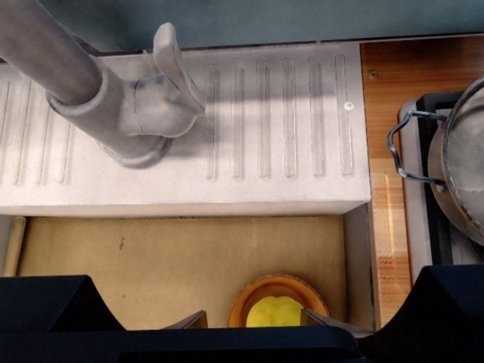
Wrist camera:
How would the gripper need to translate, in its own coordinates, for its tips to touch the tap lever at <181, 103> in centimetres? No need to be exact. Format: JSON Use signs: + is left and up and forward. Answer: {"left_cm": 4, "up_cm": 8, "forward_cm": 7}
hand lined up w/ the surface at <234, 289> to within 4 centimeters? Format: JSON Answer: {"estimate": false}
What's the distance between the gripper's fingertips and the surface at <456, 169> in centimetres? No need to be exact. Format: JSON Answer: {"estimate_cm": 13}
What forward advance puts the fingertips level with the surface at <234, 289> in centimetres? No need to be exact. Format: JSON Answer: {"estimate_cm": 11}
